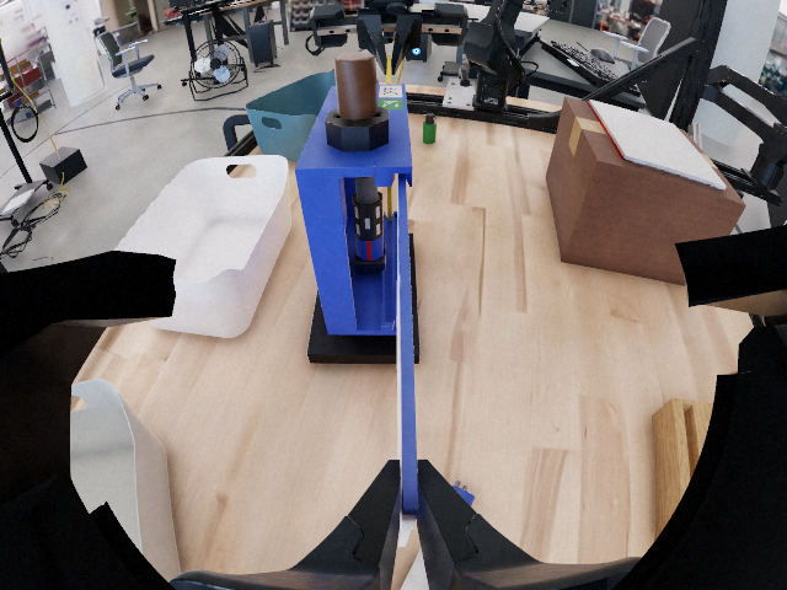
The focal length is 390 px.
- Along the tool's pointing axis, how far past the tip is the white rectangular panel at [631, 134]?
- 25.7 cm.
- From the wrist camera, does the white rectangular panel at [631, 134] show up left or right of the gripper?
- Right.
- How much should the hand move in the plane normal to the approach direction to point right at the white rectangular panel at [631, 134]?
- Right: 24.6 cm and up: 17.6 cm.
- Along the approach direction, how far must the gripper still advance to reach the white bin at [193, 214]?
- 31.2 cm.
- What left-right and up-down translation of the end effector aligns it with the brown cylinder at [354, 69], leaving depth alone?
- Left: 2.3 cm and up: 15.1 cm.
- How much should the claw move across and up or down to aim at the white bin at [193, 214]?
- Left: 23.6 cm and up: 8.7 cm.
